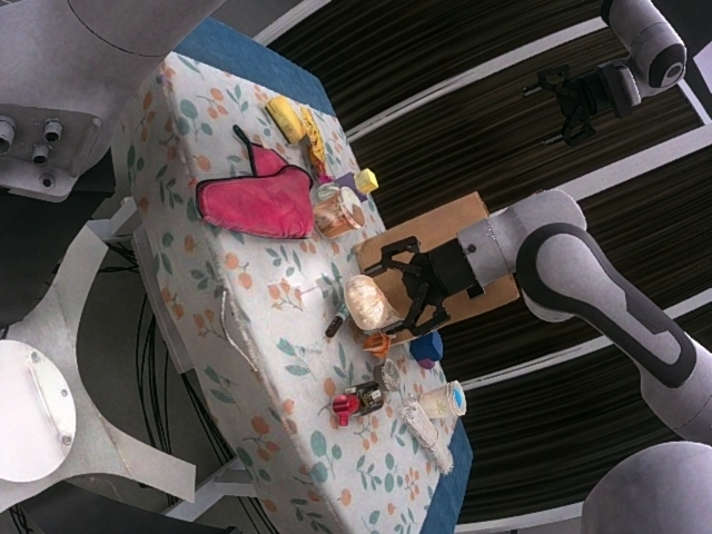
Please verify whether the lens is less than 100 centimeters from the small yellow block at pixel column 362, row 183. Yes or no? Yes.
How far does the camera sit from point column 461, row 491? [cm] About 75.0 centimeters.
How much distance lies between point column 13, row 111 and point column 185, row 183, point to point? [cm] About 25.4 centimeters.
